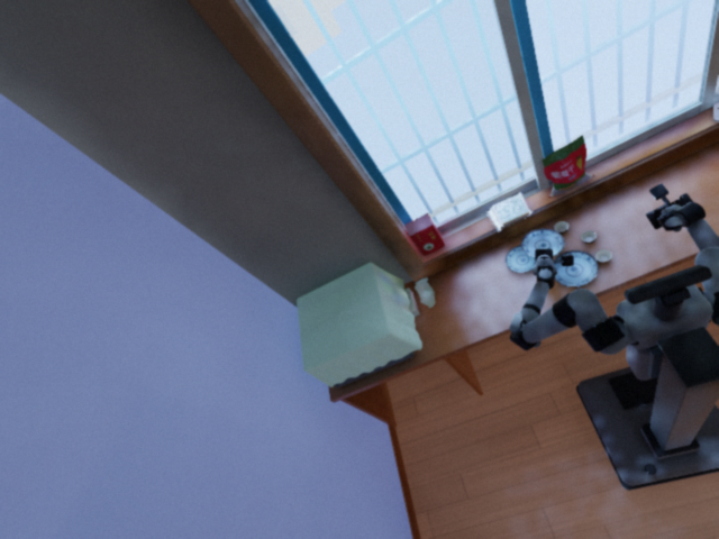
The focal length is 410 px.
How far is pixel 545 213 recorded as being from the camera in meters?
1.885

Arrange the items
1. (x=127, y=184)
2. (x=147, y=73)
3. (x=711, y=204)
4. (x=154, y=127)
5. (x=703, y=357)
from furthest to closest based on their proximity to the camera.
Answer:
1. (x=711, y=204)
2. (x=127, y=184)
3. (x=154, y=127)
4. (x=147, y=73)
5. (x=703, y=357)

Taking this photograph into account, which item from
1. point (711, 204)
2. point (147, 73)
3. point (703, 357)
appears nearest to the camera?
point (703, 357)

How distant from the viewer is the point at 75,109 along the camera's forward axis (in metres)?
1.187

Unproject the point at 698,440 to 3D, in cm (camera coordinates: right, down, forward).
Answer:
(141.0, 71.3, 170.1)

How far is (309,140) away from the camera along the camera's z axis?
138.3 cm

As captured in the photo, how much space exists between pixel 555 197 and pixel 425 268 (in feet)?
2.217

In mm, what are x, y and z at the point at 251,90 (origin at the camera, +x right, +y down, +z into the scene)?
(-327, -541, 1234)

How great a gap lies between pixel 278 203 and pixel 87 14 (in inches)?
30.41

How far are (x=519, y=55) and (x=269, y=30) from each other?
0.832m

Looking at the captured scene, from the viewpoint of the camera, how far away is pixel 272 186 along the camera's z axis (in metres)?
1.518

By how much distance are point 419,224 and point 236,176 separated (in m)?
0.855

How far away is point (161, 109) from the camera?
123.0 centimetres

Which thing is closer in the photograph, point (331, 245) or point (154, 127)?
point (154, 127)

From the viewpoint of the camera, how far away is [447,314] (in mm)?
1928

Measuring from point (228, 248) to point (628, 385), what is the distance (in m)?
1.922

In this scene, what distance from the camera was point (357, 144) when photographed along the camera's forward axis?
1592mm

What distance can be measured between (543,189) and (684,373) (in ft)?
3.615

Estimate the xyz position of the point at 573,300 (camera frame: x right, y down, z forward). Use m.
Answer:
(0.613, 0.088, 1.170)

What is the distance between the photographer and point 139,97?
1192mm

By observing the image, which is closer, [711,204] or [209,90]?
[209,90]

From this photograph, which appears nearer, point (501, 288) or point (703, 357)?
point (703, 357)

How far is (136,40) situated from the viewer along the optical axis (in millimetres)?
1082
